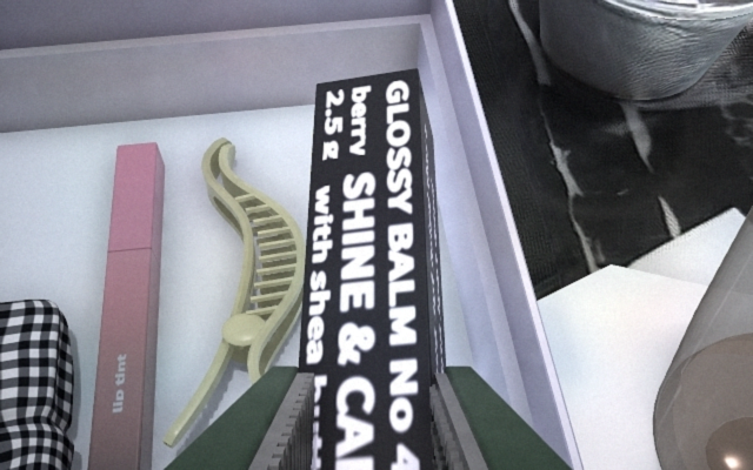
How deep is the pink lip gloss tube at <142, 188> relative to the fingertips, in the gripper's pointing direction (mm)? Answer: 113 millimetres.
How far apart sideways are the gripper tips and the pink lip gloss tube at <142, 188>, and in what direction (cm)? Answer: Left 7.3 centimetres.
